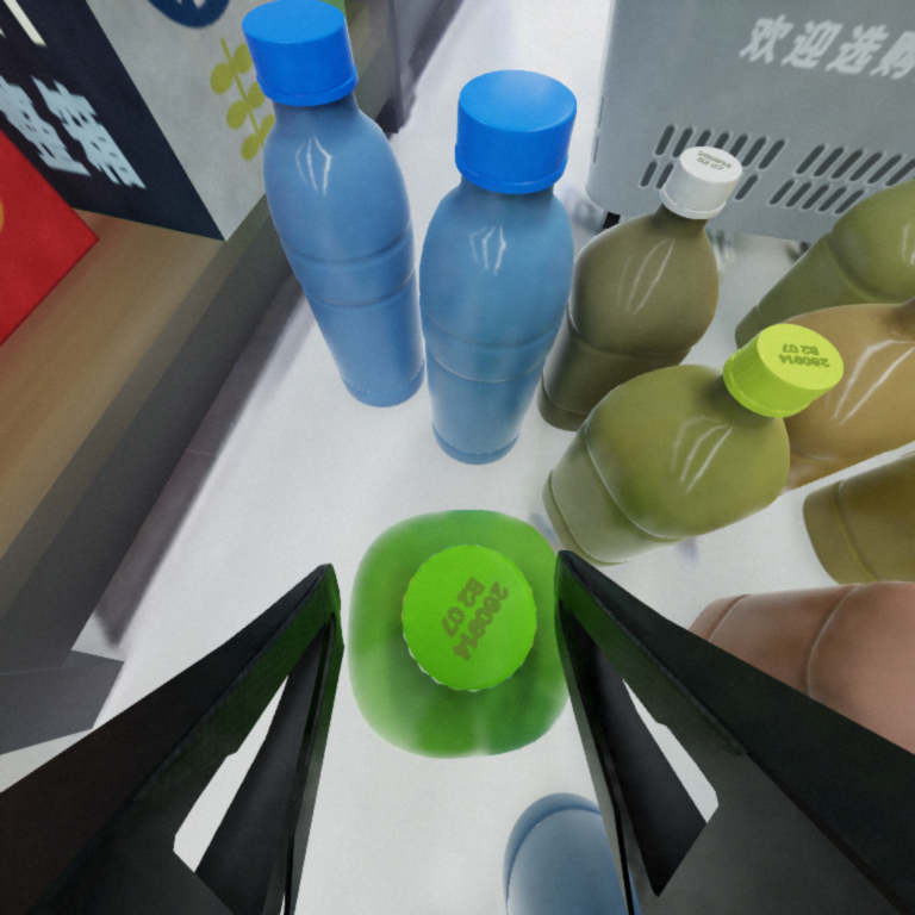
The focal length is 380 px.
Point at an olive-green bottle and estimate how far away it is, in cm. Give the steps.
Position in the image: (623, 487)
Endpoints: (632, 377), (690, 538)
Apparent size = sqrt((690 - 632)**2 + (538 - 377)**2) = 171 px
Physical size ~ 8.4 cm
Distance = focal length * physical size / apparent size = 380 * 8.4 / 171 = 18.7 cm
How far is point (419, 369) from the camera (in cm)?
33.7
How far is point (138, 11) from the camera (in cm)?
18.1
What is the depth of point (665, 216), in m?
0.20
